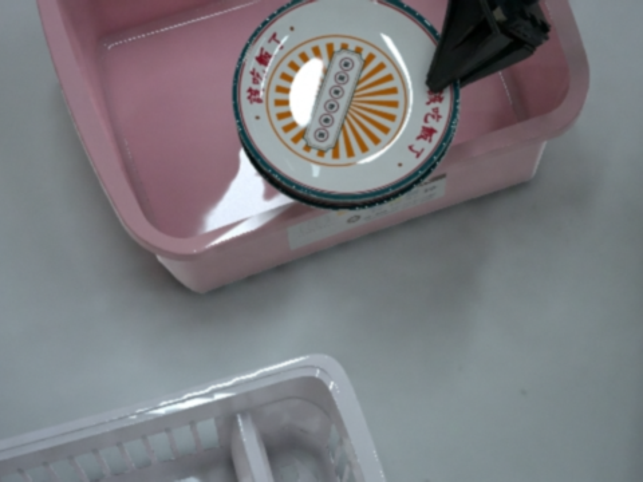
**Question:** the depth at the white plate at pixel x=356, y=98 (meters)? Return JSON.
**Answer:** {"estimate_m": 1.23}

**Question:** Now determine: the surface at x=275, y=374 or the surface at x=220, y=170, which is farther from the camera? Return JSON.
**Answer:** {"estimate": "surface at x=220, y=170"}

**Question:** I want to know how far the surface at x=359, y=126 is from the camera. Give it in meters. Return JSON.
**Answer:** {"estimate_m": 1.23}

**Question:** depth of the surface at x=634, y=324
Give it in meters. Return JSON.
**Answer:** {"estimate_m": 1.39}

**Question:** How far is the surface at x=525, y=295 from where the picture was taken (meters)? Return JSON.
**Answer:** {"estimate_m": 1.40}

**Question:** What's the range from the camera to the surface at x=351, y=11 (meters)? Return JSON.
**Answer:** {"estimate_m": 1.25}

